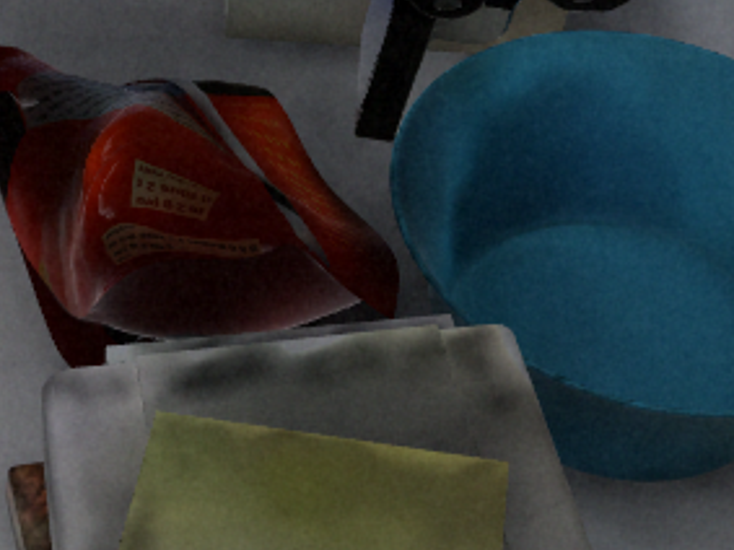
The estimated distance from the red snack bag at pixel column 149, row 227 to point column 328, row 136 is 162 millimeters.
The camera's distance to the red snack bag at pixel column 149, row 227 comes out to 507 millimeters.
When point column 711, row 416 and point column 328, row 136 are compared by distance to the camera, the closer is point column 711, row 416.
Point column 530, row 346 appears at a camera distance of 588 millimeters.
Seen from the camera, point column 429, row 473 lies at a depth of 355 millimeters.
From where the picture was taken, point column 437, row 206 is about 580 millimeters away.
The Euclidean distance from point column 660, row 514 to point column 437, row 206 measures 130 millimeters.
